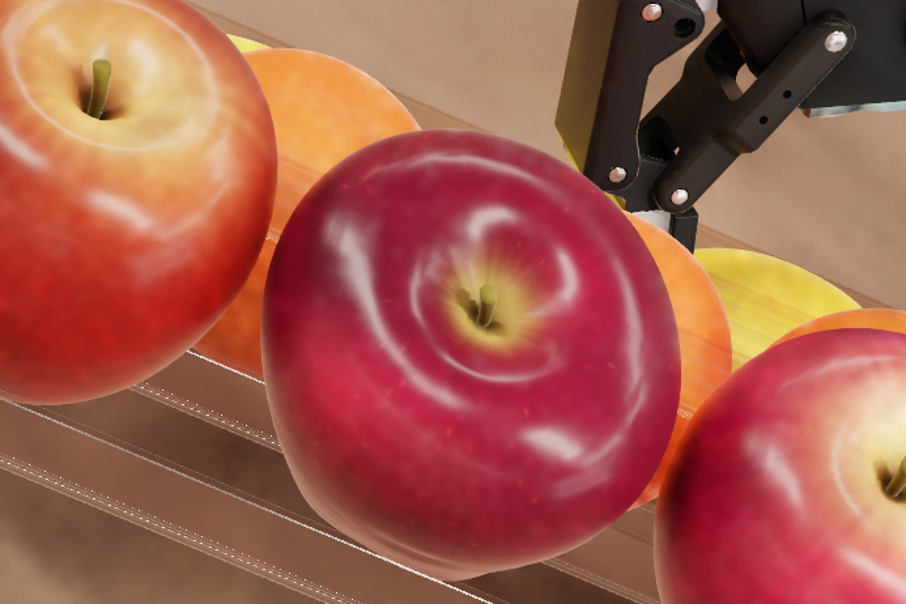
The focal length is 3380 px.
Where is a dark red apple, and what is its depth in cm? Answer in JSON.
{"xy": [434, 309], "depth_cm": 62.2}
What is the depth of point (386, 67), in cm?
96.8
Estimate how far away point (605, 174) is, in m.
0.836
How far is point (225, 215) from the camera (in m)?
0.621
